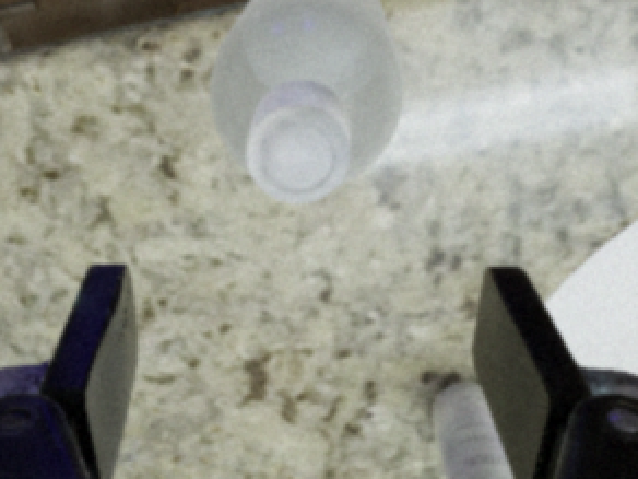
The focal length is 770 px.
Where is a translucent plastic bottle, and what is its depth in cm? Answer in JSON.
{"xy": [324, 9], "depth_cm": 21.8}
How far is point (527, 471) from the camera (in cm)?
11.5
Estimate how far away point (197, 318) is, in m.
0.401
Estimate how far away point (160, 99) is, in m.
0.350
